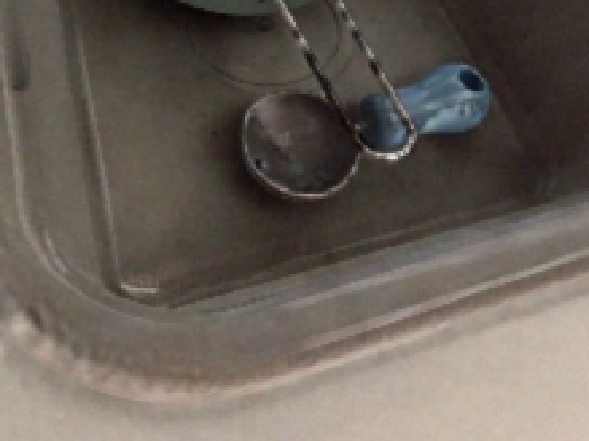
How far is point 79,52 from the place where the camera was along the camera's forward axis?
19.7cm

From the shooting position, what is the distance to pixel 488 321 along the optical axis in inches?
4.34

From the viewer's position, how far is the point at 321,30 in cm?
21.5

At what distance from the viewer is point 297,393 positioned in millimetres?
101

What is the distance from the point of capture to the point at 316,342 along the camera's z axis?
9.9 centimetres

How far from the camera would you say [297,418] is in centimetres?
10.0

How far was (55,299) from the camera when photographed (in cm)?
9.6

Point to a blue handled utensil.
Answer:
(283, 143)

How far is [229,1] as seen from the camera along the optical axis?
18.7cm
